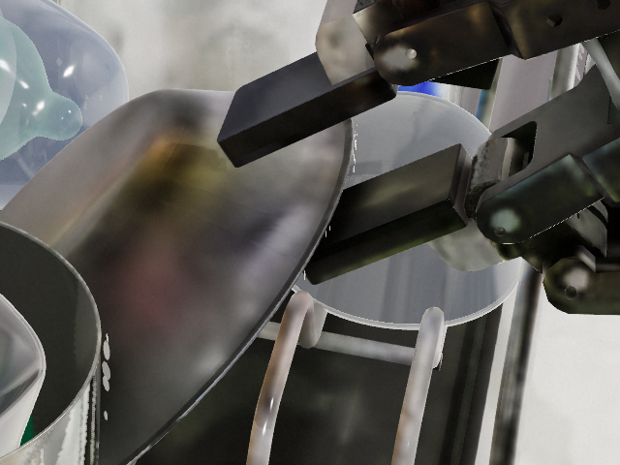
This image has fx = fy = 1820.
- Find the depth of the surface at (32, 240). Give it in m.
- 0.309 meters
- Find the depth of the surface at (322, 193). Give it in m.
- 0.367 meters
- Find the depth of the surface at (182, 31). Give it in m.
- 0.455 meters
- Find the depth of the surface at (80, 11). Give it in m.
- 0.470 meters
- Find the depth of the surface at (269, 223). Give it in m.
- 0.360 meters
- Find the depth of the surface at (108, 297). Give it in m.
- 0.353 meters
- Let me know the depth of the surface at (593, 196). Give it in m.
- 0.338 meters
- Work out how far the surface at (593, 196) is from the surface at (269, 223). Give it in m.
- 0.065 meters
